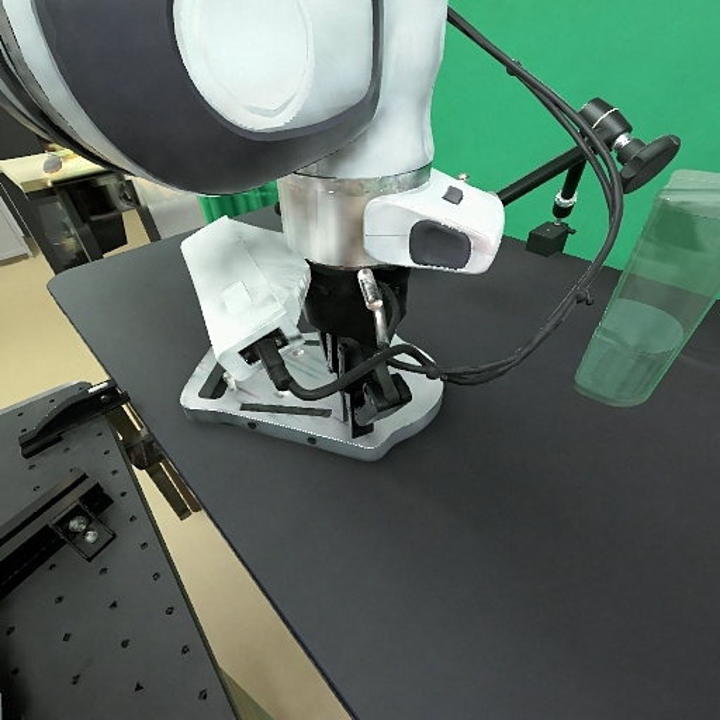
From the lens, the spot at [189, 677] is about 24.9 cm away.
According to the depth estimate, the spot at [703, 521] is 32.5 cm from the camera.
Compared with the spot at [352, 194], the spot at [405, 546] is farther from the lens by 12.5 cm.
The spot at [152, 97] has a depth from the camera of 10.5 cm.
